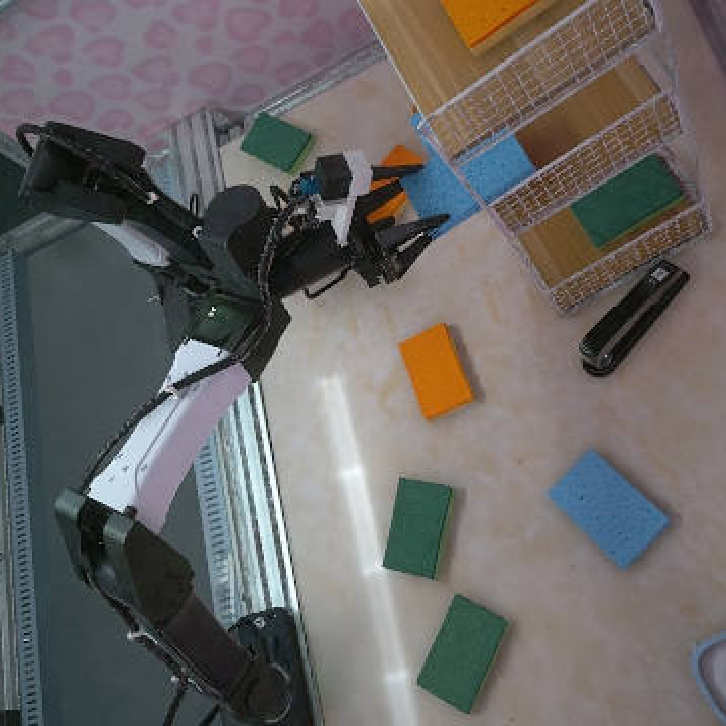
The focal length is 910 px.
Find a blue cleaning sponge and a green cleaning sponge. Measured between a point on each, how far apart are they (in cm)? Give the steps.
Blue cleaning sponge: at (614, 499), depth ≈ 101.1 cm
Green cleaning sponge: at (462, 654), depth ≈ 104.1 cm
Gap across the image ≈ 24.6 cm
Depth gap = 104.1 - 101.1 = 3.0 cm
Total distance = √(gap across the image² + depth gap²) = √(24.6² + 3.0²) = 24.8 cm
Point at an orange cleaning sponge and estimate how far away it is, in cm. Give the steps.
Position in the image: (440, 374)
Opposite edges: (420, 332), (451, 413)
Span in the image = √((451 - 420)² + (413 - 332)²) = 87 px
Physical span ≈ 11.5 cm
Distance = focal length · physical span / span in the image = 910 · 11.5 / 87 = 120.3 cm
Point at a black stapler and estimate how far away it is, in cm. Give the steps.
Position in the image: (597, 343)
Opposite edges: (585, 370), (672, 264)
Span in the image = √((672 - 585)² + (370 - 264)²) = 137 px
Physical span ≈ 15.5 cm
Distance = focal length · physical span / span in the image = 910 · 15.5 / 137 = 103.0 cm
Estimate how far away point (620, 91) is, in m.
0.882
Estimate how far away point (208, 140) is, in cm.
149.9
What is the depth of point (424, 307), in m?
1.211
